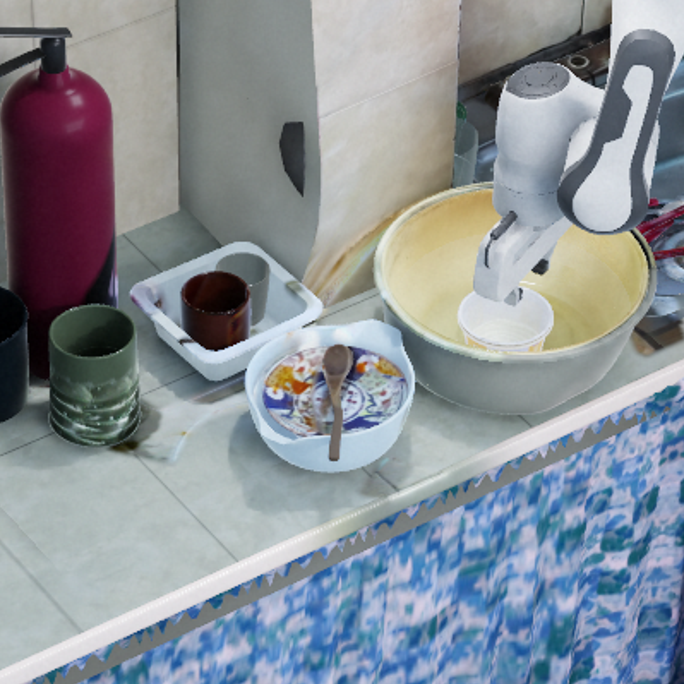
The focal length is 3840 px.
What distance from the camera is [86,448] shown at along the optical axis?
431.6cm

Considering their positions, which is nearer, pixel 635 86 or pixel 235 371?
pixel 635 86

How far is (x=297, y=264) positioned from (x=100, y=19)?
1.188 feet

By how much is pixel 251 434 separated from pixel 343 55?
1.442ft

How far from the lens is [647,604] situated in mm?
4718

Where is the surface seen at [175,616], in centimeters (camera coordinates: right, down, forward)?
(-18.0, 29.7, 415.6)

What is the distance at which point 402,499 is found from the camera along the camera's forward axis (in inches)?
168.05

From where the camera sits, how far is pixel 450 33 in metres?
4.365

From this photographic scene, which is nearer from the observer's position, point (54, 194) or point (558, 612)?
point (54, 194)

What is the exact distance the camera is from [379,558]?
4.329 meters

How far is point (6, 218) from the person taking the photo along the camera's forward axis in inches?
169.32

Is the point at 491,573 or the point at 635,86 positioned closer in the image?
the point at 635,86

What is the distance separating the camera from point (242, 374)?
14.492 ft

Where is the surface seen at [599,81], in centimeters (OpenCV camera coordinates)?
(32.4, -32.8, 485.1)

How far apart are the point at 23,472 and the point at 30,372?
0.544 feet

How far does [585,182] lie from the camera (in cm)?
416.6

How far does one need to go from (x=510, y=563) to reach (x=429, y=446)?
0.239m
